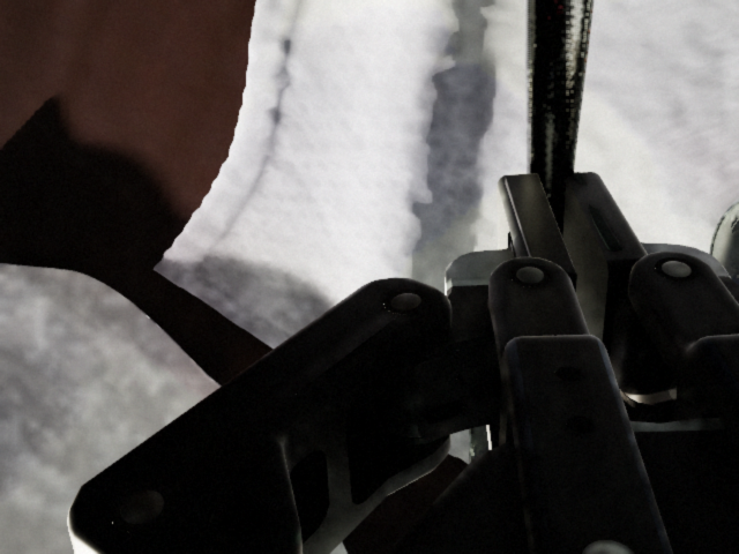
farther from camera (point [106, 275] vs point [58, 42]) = point [106, 275]
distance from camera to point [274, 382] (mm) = 106
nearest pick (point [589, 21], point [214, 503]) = point [214, 503]
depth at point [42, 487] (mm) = 278
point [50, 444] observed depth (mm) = 273
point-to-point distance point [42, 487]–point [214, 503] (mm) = 213
